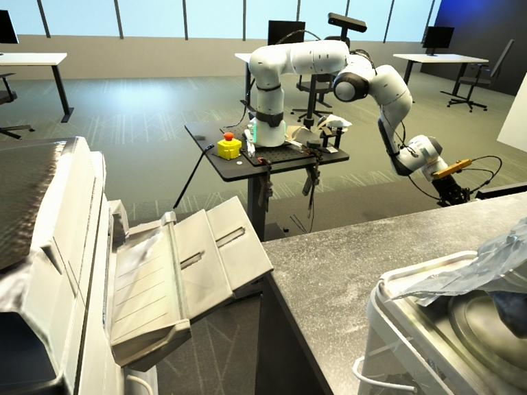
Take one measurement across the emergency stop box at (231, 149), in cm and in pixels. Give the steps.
Actual size ~ 11.5 cm
Opposite edges: (218, 141), (241, 155)
Apparent size = sqrt((241 - 218)**2 + (155 - 141)**2) = 27 px
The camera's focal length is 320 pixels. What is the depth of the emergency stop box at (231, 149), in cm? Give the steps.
Depth = focal length * actual size / apparent size = 320 * 11.5 / 27 = 136.3 cm
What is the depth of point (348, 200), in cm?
267.8
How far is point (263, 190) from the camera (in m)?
1.31
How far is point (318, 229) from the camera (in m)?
2.31
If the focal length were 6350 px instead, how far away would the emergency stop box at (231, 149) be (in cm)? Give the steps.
Depth = focal length * actual size / apparent size = 6350 * 11.5 / 27 = 2704.6 cm
